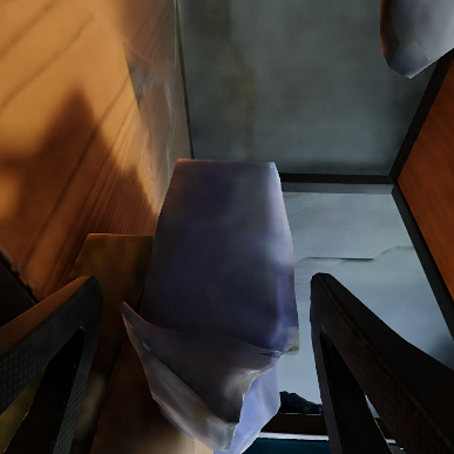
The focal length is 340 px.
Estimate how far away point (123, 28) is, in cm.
19.0
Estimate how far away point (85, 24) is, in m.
0.144
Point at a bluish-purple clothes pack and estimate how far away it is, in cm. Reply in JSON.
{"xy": [191, 368], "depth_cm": 6.2}
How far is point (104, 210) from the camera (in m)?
0.168
